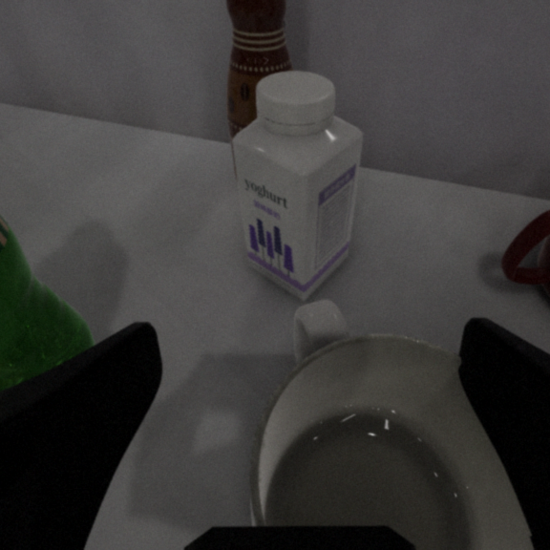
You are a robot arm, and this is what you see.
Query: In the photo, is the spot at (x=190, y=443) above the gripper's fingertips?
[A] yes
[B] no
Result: [B]
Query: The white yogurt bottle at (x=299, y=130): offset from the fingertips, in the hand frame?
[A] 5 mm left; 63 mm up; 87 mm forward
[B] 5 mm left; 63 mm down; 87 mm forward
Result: [A]
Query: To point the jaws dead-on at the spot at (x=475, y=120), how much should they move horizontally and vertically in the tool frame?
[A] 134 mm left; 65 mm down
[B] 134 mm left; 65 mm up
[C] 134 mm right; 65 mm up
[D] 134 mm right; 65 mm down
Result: [C]
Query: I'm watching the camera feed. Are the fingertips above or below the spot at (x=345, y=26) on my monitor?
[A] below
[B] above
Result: [A]
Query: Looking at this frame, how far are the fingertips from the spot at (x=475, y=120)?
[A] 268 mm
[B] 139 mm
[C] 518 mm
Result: [A]
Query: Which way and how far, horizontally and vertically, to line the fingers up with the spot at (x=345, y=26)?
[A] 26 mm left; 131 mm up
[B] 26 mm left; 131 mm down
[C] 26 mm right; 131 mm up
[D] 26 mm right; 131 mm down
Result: [C]
